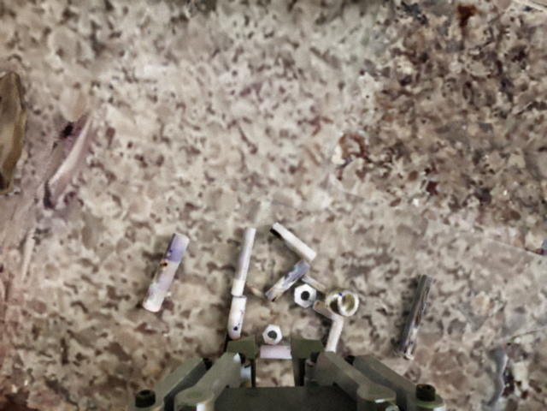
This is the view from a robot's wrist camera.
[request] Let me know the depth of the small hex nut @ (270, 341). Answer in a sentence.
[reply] Seen from the camera, the small hex nut @ (270, 341) lies at a depth of 230 mm.
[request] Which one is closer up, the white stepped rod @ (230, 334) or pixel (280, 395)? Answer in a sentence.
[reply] Checking the white stepped rod @ (230, 334) against pixel (280, 395), the one with less depth is pixel (280, 395).
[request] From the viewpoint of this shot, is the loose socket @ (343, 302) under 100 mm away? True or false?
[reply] False.
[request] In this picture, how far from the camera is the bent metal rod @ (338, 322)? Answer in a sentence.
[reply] From where the picture was taken, the bent metal rod @ (338, 322) is about 231 mm away.
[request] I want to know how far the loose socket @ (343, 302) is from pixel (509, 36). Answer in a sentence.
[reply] The direct distance between the loose socket @ (343, 302) and pixel (509, 36) works out to 191 mm.
